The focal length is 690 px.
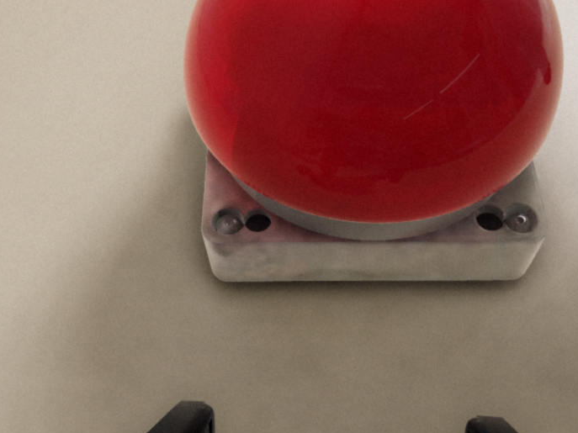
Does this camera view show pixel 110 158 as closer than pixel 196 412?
No

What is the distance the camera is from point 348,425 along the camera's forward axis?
16.4 centimetres

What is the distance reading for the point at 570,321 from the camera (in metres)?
0.176

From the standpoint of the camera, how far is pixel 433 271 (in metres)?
0.177

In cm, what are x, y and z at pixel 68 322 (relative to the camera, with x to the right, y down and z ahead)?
(-5.8, 2.8, 18.1)

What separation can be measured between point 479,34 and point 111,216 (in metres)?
0.114

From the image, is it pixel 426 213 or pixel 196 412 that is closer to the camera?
pixel 196 412

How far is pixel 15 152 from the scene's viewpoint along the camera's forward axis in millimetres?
212

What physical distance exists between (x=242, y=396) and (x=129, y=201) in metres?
0.069

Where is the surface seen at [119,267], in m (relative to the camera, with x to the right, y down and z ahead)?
(-0.047, 0.014, 0.189)

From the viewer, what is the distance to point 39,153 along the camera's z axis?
0.695 ft

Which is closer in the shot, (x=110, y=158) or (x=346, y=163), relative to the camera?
(x=346, y=163)

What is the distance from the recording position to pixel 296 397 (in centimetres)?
16.8

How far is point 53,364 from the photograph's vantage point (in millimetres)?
175

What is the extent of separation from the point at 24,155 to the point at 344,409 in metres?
0.124

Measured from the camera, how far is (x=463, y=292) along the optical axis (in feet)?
0.596
